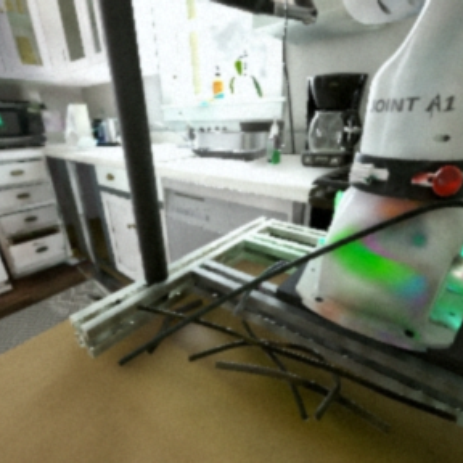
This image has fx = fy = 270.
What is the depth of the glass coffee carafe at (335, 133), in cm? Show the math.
True size ≈ 13.5 cm
Edges: (335, 112), (335, 152)
Size in the image = 152 − 112 = 40 px
Distance = focal length × true size / size in the image = 270 × 13.5 / 40 = 91.1 cm
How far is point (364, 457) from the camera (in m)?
0.195
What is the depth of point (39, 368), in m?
0.270
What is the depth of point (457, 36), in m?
0.213
